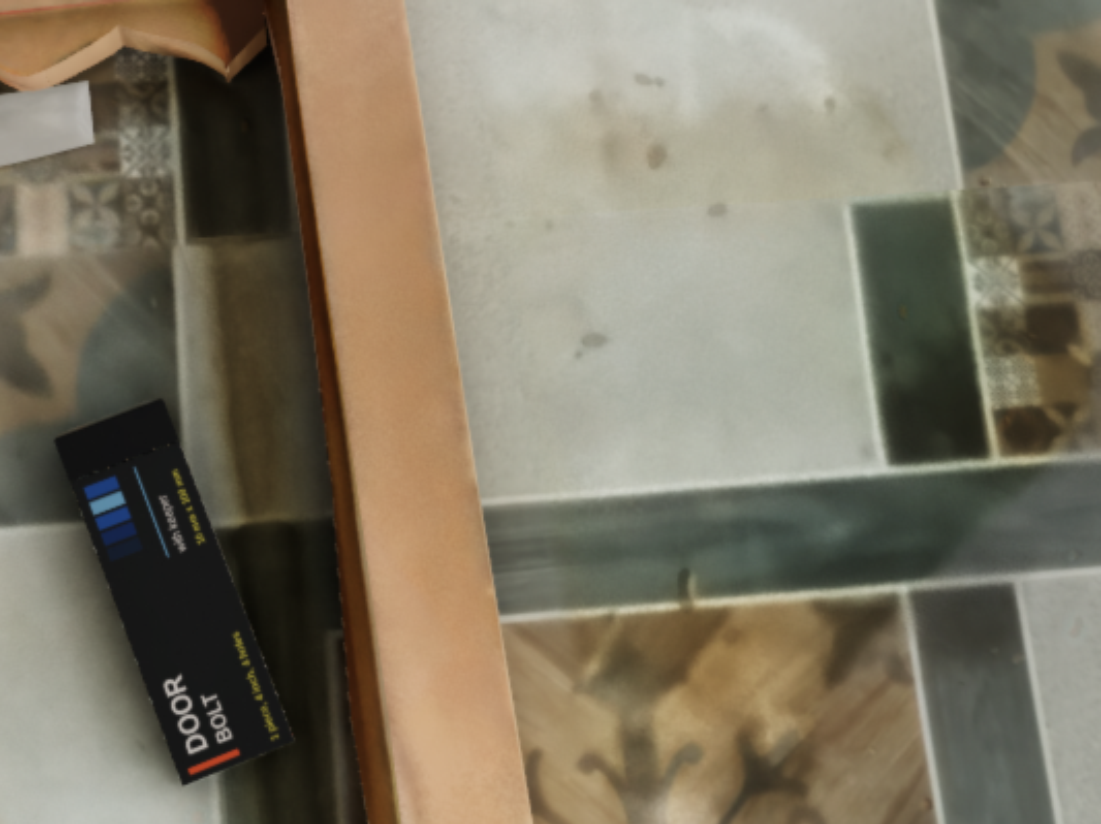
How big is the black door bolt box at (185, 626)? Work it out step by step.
True span ≈ 15.4 cm
Edges: (105, 416), (239, 765)
Span in the image = √((239 − 105)² + (765 − 416)²) = 374 px
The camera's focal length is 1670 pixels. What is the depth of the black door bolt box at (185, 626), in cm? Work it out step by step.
Distance from the camera = focal length × true span / span in the image = 1670 × 15.4 / 374 = 68.8 cm
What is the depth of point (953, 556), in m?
0.731
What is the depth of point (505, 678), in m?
0.676
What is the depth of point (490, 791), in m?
0.666
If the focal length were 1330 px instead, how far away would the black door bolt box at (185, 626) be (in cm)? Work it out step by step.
Distance from the camera = focal length × true span / span in the image = 1330 × 15.4 / 374 = 54.8 cm
